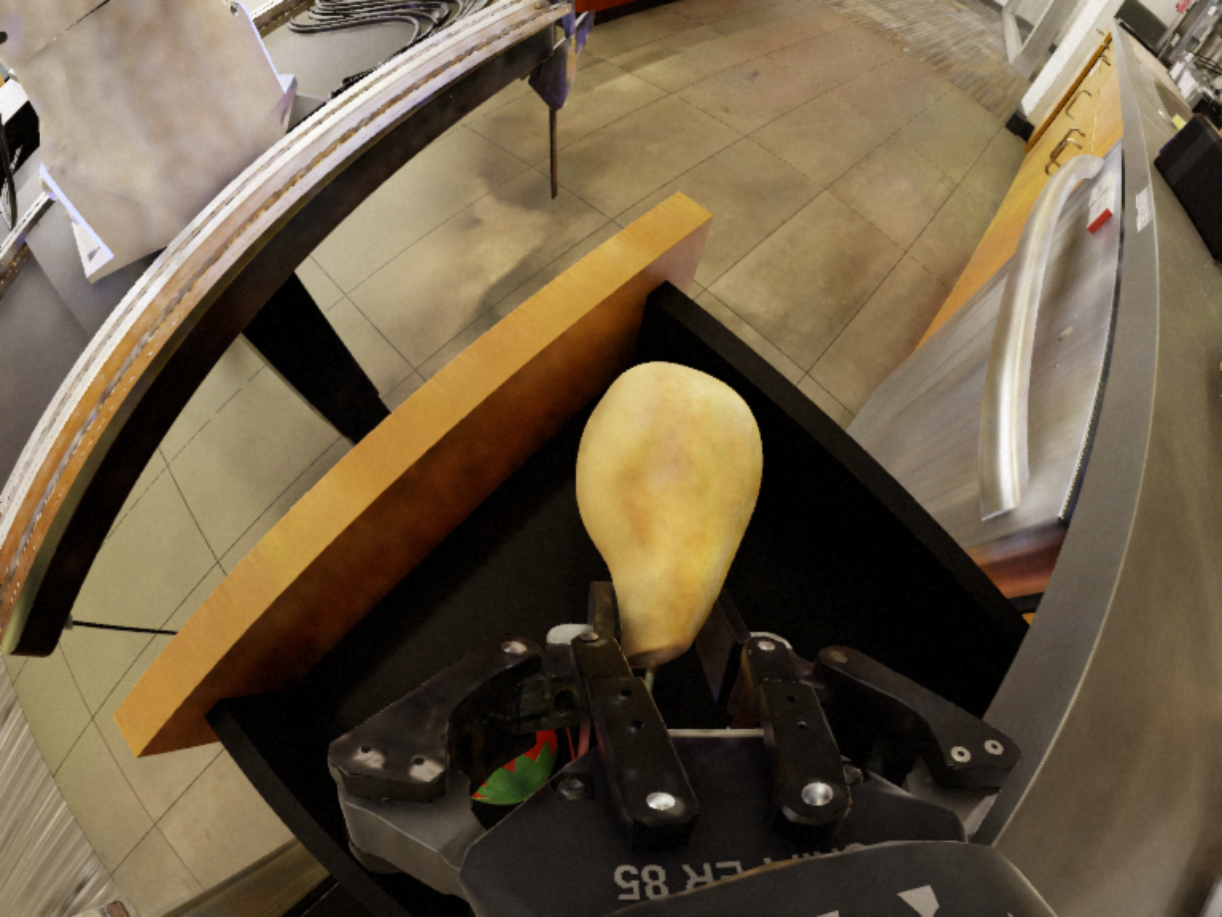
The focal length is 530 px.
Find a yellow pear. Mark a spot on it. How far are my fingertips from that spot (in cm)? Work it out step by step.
Where the fingertips would meet: at (653, 614), depth ~ 16.9 cm
Yellow pear: at (667, 530), depth ~ 14.8 cm
Ahead = object depth - fingertip depth = 14.8 - 16.9 = -2.1 cm
Right of the fingertips ~ 0.2 cm
Down from the fingertips ~ -3.1 cm
Straight-line distance = sqrt(ahead**2 + right**2 + down**2) = sqrt((-2.1)**2 + 0.2**2 + (-3.1)**2) = 3.7 cm
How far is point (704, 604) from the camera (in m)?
0.15
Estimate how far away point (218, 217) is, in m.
0.19
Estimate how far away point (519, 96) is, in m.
1.39
